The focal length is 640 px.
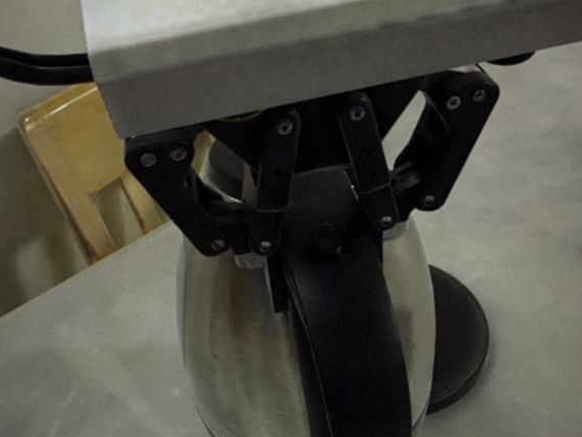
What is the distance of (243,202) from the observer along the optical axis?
267mm

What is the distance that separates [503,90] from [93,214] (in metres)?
0.54

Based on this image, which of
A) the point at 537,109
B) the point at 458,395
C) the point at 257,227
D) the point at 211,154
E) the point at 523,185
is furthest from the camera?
the point at 537,109

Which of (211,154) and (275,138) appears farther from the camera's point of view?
(211,154)

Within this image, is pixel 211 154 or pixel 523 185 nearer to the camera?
pixel 211 154

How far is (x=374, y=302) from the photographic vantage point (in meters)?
0.24

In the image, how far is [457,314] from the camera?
1.730 feet

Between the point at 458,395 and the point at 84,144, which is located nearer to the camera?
the point at 458,395

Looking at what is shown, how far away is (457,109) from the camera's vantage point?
23.3 cm

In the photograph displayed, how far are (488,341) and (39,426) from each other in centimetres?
35.9

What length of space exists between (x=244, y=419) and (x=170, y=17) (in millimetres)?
282

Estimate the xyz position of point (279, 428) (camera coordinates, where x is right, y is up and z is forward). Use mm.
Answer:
(-6, -112, 342)

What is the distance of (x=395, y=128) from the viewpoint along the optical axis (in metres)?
0.79

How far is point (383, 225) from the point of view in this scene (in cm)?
25.9

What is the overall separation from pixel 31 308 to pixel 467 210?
1.438ft

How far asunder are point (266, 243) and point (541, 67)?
74.0 centimetres

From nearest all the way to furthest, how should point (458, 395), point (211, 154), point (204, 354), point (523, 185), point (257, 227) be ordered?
point (257, 227), point (211, 154), point (204, 354), point (458, 395), point (523, 185)

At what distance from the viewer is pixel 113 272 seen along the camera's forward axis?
0.63m

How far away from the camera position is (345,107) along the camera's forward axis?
21.7 centimetres

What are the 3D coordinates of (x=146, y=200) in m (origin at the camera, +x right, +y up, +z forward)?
(-0.161, 0.020, 0.710)

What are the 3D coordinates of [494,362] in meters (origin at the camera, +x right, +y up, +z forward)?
(0.161, -0.114, 0.511)

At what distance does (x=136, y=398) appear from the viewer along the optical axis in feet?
1.68

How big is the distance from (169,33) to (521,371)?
0.47 meters
